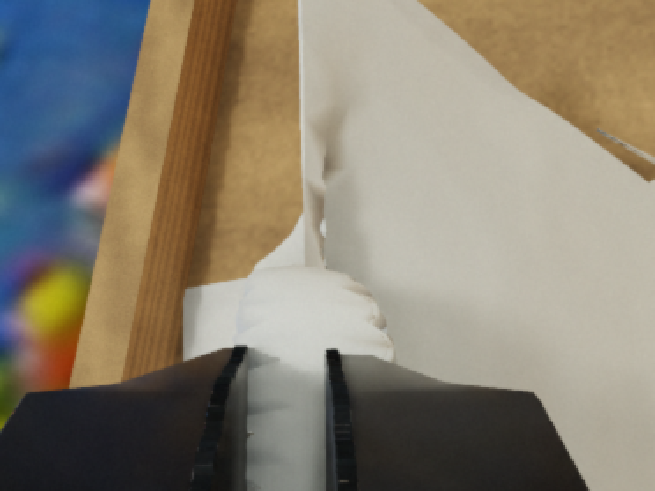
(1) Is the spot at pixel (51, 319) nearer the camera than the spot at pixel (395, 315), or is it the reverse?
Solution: The spot at pixel (395, 315).
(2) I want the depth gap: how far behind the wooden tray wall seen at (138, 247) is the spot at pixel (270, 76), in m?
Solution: 0.030 m.
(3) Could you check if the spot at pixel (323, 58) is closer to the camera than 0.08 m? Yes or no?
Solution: No.
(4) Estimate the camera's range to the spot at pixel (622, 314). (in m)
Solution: 0.164 m.
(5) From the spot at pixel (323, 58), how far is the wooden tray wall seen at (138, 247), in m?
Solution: 0.069 m.
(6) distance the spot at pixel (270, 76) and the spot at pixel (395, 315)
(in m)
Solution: 0.100 m.
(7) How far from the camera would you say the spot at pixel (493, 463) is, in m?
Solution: 0.072 m.
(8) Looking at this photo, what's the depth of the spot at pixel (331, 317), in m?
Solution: 0.112 m.
